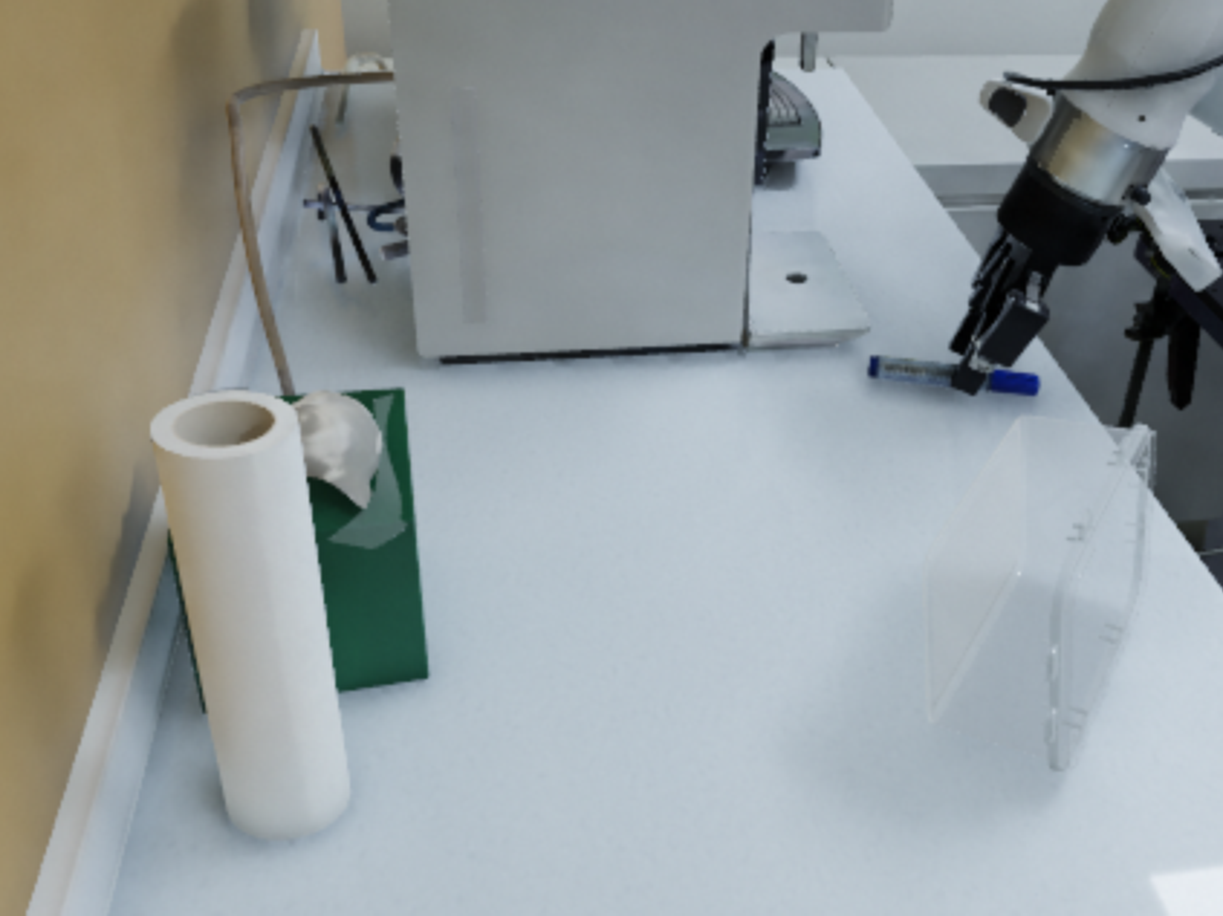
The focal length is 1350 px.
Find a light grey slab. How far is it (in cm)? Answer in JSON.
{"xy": [758, 342], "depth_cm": 103.7}
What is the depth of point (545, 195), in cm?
93.5
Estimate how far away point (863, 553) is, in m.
0.84
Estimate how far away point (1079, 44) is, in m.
2.20
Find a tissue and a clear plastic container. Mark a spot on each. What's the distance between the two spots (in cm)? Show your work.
Tissue: at (328, 426), depth ≈ 66.9 cm
Clear plastic container: at (1065, 530), depth ≈ 66.9 cm
Difference in the image plane ≈ 36.9 cm
Depth difference = 66.9 - 66.9 = 0.0 cm
Total distance = √(difference in the image plane² + depth difference²) = √(36.9² + 0.0²) = 36.9 cm
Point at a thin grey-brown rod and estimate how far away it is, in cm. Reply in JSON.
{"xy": [287, 388], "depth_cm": 89.1}
